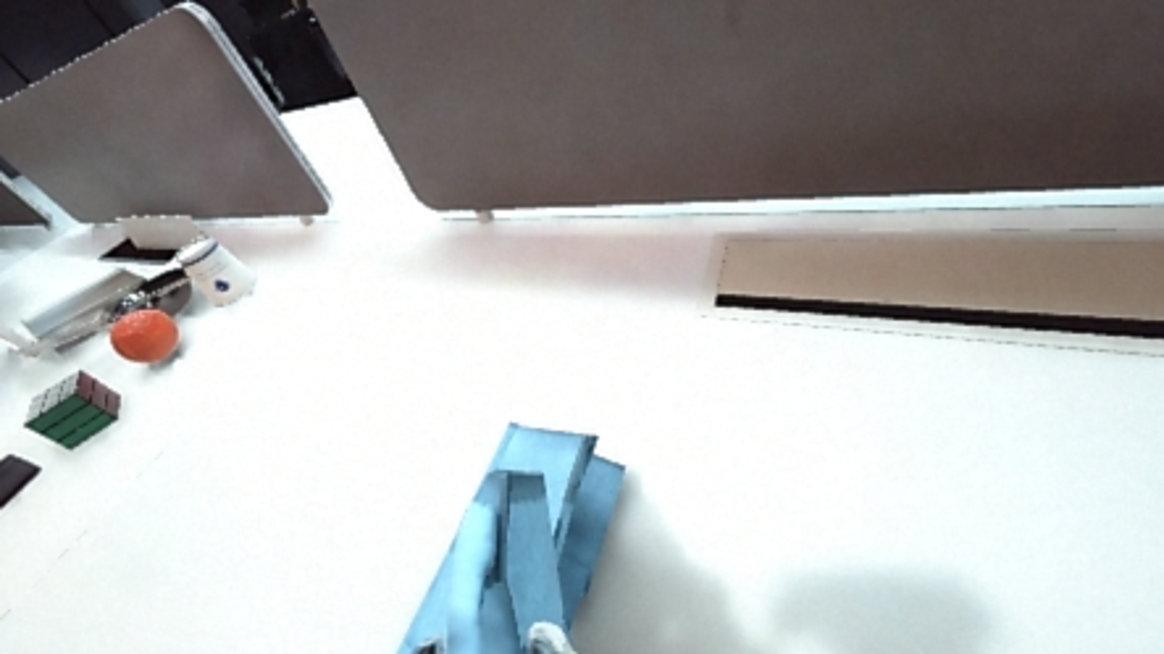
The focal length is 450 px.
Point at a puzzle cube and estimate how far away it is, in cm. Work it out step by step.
Location: (80, 413)
Opposite edges: (55, 385), (90, 438)
Size in the image = √((90 − 55)² + (438 − 385)²) = 64 px
Real size ≈ 7.5 cm
Depth = focal length × real size / size in the image = 450 × 7.5 / 64 = 52.7 cm
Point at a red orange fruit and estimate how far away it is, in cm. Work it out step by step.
Location: (151, 327)
Opposite edges: (144, 310), (144, 364)
Size in the image = 364 − 310 = 54 px
Real size ≈ 7.2 cm
Depth = focal length × real size / size in the image = 450 × 7.2 / 54 = 60.0 cm
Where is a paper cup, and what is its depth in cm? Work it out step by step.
Location: (219, 266)
Opposite edges: (189, 244), (241, 296)
Size in the image = √((241 − 189)² + (296 − 244)²) = 74 px
Real size ≈ 10.6 cm
Depth = focal length × real size / size in the image = 450 × 10.6 / 74 = 64.5 cm
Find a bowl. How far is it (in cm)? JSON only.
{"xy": [177, 298], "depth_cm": 70.1}
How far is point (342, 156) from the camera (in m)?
1.06
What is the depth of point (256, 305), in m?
0.66
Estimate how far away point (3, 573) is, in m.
0.43
